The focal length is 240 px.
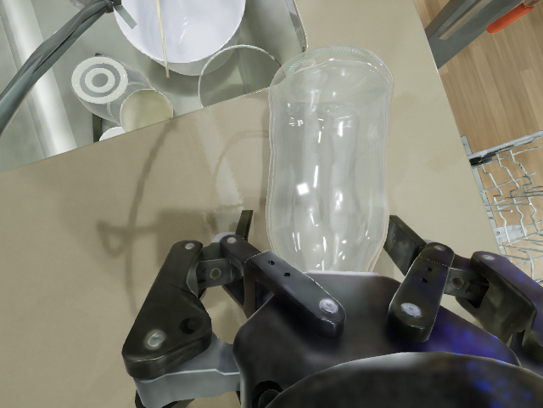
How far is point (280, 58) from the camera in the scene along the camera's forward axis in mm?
305

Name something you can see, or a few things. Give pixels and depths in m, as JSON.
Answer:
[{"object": "chopstick", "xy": [164, 52], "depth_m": 0.313}, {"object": "clear glass container", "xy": [326, 131], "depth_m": 0.120}]

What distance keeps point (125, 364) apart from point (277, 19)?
0.319 metres

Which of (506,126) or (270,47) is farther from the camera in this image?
(506,126)

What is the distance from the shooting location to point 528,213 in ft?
3.667

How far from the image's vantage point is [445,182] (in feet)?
0.635

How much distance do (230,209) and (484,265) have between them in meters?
0.154

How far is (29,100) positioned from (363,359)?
57.6 cm

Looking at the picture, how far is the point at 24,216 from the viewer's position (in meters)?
0.189

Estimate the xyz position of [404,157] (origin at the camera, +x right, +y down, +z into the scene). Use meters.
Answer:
(0.107, -0.037, 0.194)

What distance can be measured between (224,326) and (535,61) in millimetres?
1766

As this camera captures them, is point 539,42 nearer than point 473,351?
No

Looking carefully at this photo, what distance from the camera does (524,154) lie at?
3.687 ft

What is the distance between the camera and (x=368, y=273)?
0.101m

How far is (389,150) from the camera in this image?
194mm

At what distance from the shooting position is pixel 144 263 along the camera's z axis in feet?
0.622

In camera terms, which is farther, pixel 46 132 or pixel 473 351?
pixel 46 132

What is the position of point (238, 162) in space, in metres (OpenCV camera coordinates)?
(-0.026, -0.033, 0.192)
